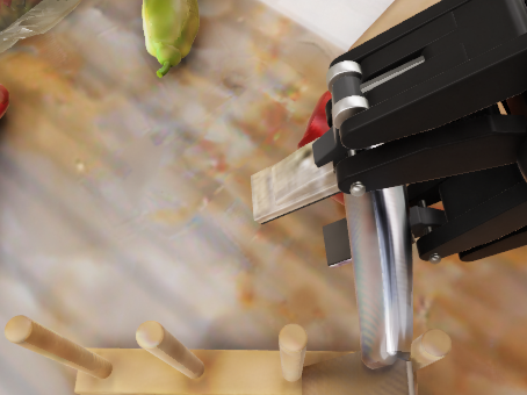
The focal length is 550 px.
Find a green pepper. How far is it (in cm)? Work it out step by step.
Location: (177, 35)
Edge pixels: (145, 38), (195, 38)
Span in pixels = 195 - 145 = 50 px
Actual span ≈ 3.0 cm
Depth = focal length * actual span / span in pixels = 550 * 3.0 / 50 = 33.0 cm
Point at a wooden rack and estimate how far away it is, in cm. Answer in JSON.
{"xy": [149, 370], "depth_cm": 25.9}
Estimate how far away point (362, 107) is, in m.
0.153
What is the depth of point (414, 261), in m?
0.289
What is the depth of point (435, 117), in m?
0.150
